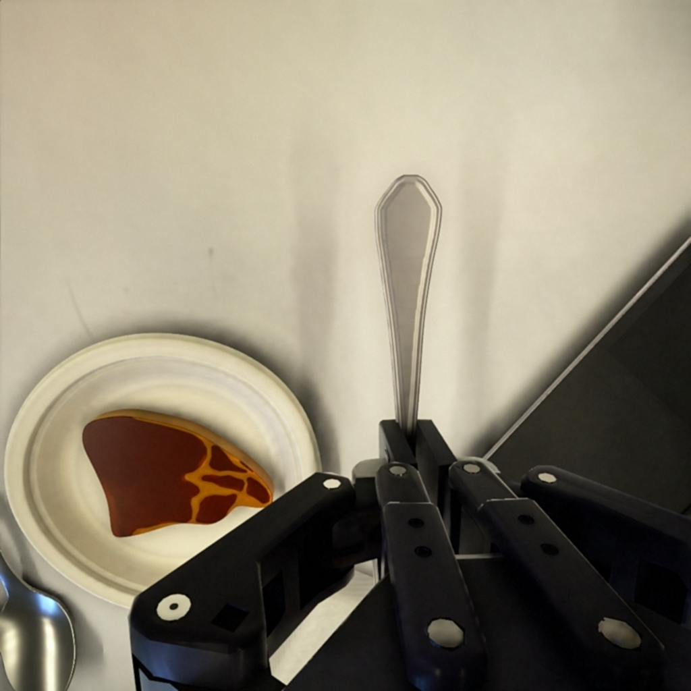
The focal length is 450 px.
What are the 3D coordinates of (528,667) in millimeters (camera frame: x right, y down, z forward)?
(27, 48, 67)

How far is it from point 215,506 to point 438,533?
0.166 meters

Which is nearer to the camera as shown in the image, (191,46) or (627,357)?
(191,46)

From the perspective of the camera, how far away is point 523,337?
23.0cm

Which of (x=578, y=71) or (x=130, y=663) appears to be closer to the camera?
(x=578, y=71)

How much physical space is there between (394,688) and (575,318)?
20.9cm

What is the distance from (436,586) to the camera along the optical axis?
0.074 m

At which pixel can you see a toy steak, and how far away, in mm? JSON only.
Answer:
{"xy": [184, 476], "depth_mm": 220}

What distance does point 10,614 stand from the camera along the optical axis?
0.240 metres

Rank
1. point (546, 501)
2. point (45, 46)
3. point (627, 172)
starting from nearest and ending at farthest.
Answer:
point (546, 501)
point (45, 46)
point (627, 172)

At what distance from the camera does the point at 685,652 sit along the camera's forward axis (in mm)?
71

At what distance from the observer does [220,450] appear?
0.218 m

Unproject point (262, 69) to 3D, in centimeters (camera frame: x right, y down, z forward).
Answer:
(-3.6, -11.9, 19.3)

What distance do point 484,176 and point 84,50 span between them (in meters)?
0.181

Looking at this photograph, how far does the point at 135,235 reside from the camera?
20.5 centimetres

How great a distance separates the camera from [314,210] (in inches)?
8.19

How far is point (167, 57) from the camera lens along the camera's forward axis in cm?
18.9

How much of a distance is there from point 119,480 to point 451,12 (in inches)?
10.35

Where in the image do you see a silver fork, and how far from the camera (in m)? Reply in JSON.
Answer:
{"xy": [397, 220], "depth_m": 0.151}
